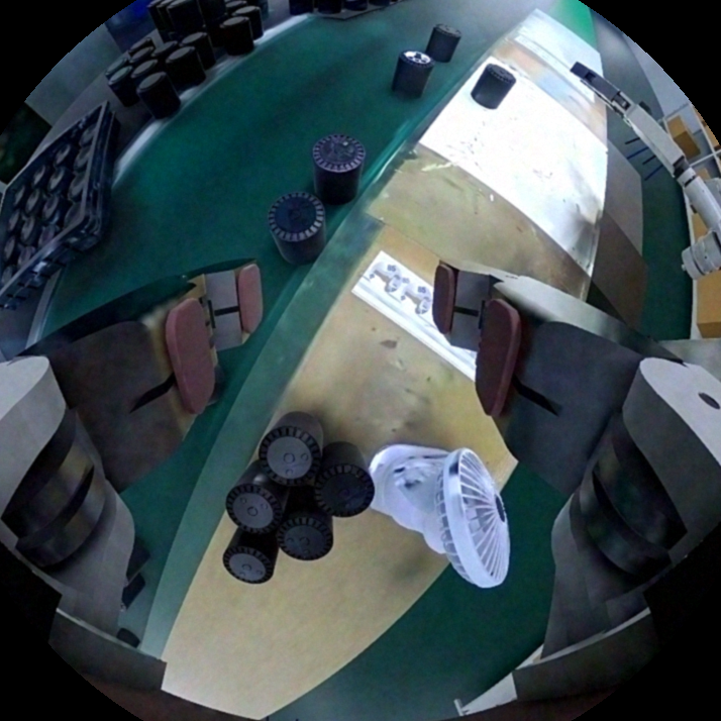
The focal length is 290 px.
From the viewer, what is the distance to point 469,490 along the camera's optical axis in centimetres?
23.6

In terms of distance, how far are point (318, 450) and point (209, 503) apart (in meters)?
0.211

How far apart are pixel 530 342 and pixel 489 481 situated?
247 millimetres

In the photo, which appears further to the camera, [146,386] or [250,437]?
[250,437]

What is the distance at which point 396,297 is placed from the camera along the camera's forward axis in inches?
13.69

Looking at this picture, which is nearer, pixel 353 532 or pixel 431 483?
pixel 431 483

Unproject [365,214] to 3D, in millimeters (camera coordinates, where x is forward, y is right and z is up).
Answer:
(347, 6, 191)

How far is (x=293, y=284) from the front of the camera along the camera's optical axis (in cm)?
34.9

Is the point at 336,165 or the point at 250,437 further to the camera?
the point at 250,437

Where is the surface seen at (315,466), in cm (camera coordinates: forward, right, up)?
(26.3, -4.3, -10.1)

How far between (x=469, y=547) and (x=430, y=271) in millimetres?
312

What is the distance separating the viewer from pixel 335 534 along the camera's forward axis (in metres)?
0.346

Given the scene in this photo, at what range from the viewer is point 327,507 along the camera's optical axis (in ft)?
0.862

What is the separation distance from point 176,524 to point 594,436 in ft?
1.632

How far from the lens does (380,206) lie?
348 mm

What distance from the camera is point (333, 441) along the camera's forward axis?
344mm

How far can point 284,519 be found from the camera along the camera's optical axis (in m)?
0.265
